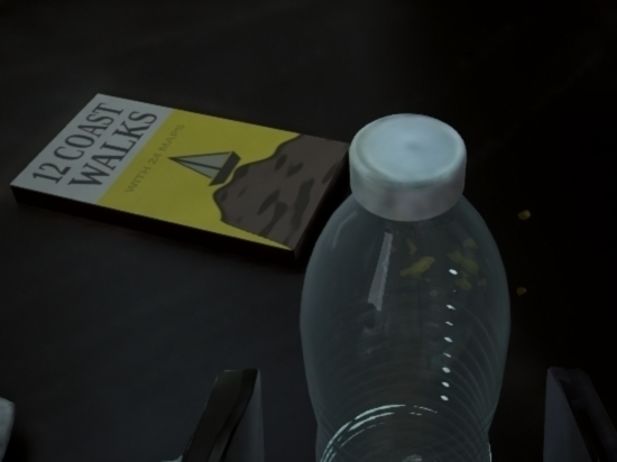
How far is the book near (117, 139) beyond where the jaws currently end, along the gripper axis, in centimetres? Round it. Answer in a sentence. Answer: Only counting the approach direction, the book near (117, 139) is forward of the fingertip plane by 35 cm.
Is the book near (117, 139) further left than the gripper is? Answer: Yes
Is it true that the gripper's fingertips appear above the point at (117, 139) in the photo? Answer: No.
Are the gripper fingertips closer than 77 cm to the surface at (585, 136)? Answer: Yes
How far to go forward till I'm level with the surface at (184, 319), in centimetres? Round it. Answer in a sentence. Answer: The forward offset of the surface at (184, 319) from the gripper's fingertips along the gripper's pointing direction is 25 cm.
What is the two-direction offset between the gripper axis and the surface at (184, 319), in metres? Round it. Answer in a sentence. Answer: The gripper should go 0.11 m to the left and 0.09 m down.
